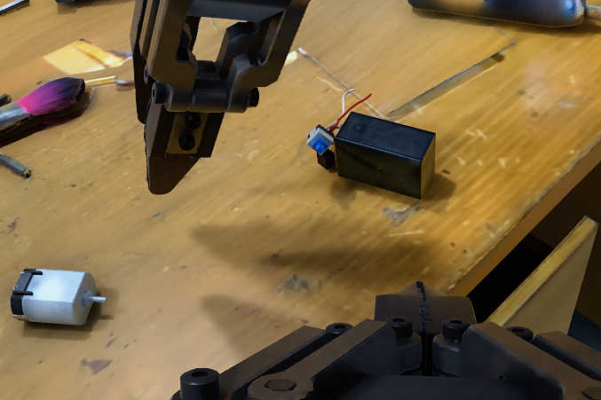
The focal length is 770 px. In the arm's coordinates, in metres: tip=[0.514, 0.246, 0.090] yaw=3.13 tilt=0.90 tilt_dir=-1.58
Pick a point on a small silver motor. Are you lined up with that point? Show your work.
Small silver motor: pixel (48, 289)
Where the gripper would land, going straight down: (416, 398)
Offset right in the picture ≈ -0.137 m
Offset up in the picture ≈ 0.021 m
Picture right, in the arm's axes = (cos(yaw), sin(yaw)) = (cos(3.13), sin(3.13)) = (-1.000, 0.012)
Picture up, in the arm's axes = (-sin(yaw), cos(yaw)) = (-0.012, -1.000)
Move = offset right * picture right + offset up * picture up = -0.137 * (-1.000, 0.012) + 0.021 * (-0.012, -1.000) = (0.137, -0.023) m
Goal = tip + move = (0.514, 0.246) + (0.137, -0.023) = (0.651, 0.223) m
Distance to move = sqrt(0.137^2 + (-0.023)^2) = 0.139 m
Lined up (within 0.02 m)? 0.139 >= 0.02, so no
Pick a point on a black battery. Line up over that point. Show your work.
Black battery: pixel (391, 160)
Where the gripper would land, going straight down: (416, 398)
Offset right in the picture ≈ -0.009 m
Offset up in the picture ≈ 0.082 m
Picture right, in the arm's axes = (cos(yaw), sin(yaw)) = (cos(3.13), sin(3.13)) = (-1.000, 0.012)
Picture up, in the arm's axes = (-sin(yaw), cos(yaw)) = (-0.012, -1.000)
Move = offset right * picture right + offset up * picture up = -0.009 * (-1.000, 0.012) + 0.082 * (-0.012, -1.000) = (0.008, -0.082) m
Goal = tip + move = (0.514, 0.246) + (0.008, -0.082) = (0.522, 0.164) m
Distance to move = sqrt(0.008^2 + (-0.082)^2) = 0.082 m
Lined up before the move (within 0.02 m)? 0.082 >= 0.02, so no
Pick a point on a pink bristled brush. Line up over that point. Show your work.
Pink bristled brush: pixel (54, 93)
Where the gripper would land, going straight down: (416, 398)
Offset right in the picture ≈ -0.172 m
Offset up in the picture ≈ 0.135 m
Picture right, in the arm's axes = (cos(yaw), sin(yaw)) = (cos(3.13), sin(3.13)) = (-1.000, 0.012)
Picture up, in the arm's axes = (-sin(yaw), cos(yaw)) = (-0.012, -1.000)
Move = offset right * picture right + offset up * picture up = -0.172 * (-1.000, 0.012) + 0.135 * (-0.012, -1.000) = (0.170, -0.137) m
Goal = tip + move = (0.514, 0.246) + (0.170, -0.137) = (0.684, 0.109) m
Distance to move = sqrt(0.170^2 + (-0.137)^2) = 0.218 m
Lined up before the move (within 0.02 m)? 0.218 >= 0.02, so no
